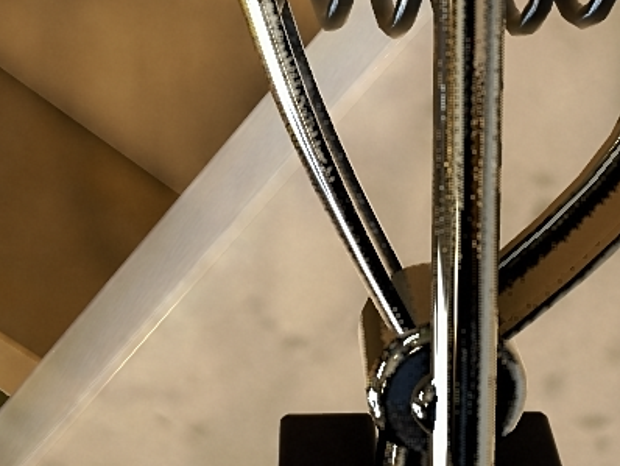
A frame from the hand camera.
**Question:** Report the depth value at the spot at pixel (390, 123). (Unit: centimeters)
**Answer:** roughly 14.9cm

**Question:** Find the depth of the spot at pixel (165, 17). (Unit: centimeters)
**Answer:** roughly 33.2cm

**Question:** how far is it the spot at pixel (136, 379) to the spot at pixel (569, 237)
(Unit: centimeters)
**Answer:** roughly 9.9cm

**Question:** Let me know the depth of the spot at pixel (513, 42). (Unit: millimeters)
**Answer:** roughly 144mm

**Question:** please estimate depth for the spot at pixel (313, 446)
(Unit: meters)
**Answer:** roughly 0.089m

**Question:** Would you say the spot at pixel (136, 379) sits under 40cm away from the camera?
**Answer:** yes

